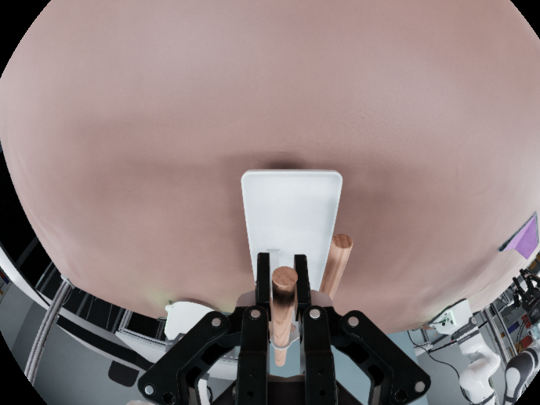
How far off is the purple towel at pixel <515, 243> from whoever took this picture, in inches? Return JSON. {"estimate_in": 14.5}
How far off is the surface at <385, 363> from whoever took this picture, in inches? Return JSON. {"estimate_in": 2.5}
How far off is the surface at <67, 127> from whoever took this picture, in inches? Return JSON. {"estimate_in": 9.1}
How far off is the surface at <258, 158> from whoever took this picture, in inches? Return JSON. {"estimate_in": 10.7}
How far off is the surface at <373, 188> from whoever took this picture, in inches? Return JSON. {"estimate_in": 11.4}
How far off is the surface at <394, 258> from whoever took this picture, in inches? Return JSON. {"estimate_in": 15.0}
